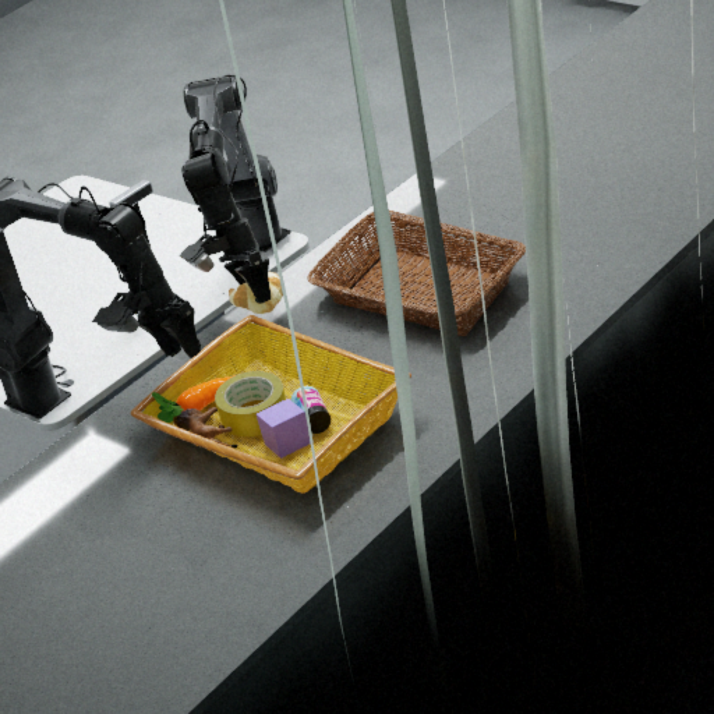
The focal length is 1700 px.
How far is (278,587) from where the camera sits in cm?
235.9

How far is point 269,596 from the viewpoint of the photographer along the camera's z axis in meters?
2.348

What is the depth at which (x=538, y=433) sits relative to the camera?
2.626m

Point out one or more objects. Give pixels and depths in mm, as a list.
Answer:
- purple block (276, 424): 2545 mm
- brown wicker basket (373, 300): 2787 mm

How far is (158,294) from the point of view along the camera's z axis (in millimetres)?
2588

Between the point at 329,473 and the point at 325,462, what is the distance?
0.054 metres

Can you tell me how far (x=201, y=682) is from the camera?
2.235m

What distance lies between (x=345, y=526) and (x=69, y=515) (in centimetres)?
43.1

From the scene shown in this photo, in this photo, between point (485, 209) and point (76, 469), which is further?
point (485, 209)

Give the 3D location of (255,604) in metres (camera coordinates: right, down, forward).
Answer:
(-0.139, 0.340, 2.338)

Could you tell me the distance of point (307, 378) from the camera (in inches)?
107.36

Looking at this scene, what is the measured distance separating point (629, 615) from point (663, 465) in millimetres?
298

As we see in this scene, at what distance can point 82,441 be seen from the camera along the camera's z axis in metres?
2.699

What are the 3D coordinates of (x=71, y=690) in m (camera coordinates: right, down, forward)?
(-0.379, 0.444, 2.258)

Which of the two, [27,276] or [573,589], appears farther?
[27,276]

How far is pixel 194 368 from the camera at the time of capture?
2729 mm

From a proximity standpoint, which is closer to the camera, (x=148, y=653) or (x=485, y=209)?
(x=148, y=653)

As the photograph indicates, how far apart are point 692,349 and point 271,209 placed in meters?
0.834
